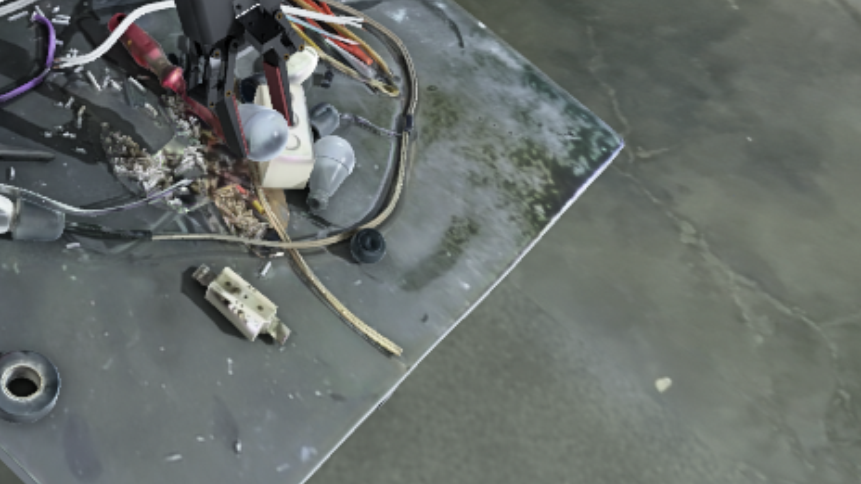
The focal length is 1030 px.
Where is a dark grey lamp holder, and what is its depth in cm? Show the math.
Position in the image: (36, 225)
Edge pixels: (15, 218), (101, 226)
Apparent size = sqrt((101 - 15)^2 + (226 - 218)^2) = 86 px
Physical size: about 8.3 cm
Distance from the camera = focal length * physical size / apparent size = 1030 * 8.3 / 86 = 99.4 cm
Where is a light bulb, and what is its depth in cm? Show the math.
Position in the image: (266, 125)
Edge pixels: (260, 106), (271, 159)
Apparent size = sqrt((271 - 260)^2 + (159 - 106)^2) = 54 px
Physical size: about 5.2 cm
Distance from the camera = focal length * physical size / apparent size = 1030 * 5.2 / 54 = 99.2 cm
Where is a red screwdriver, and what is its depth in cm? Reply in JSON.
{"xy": [167, 76], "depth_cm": 112.1}
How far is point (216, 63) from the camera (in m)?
0.905
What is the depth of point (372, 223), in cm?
110.4
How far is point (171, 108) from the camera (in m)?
1.133
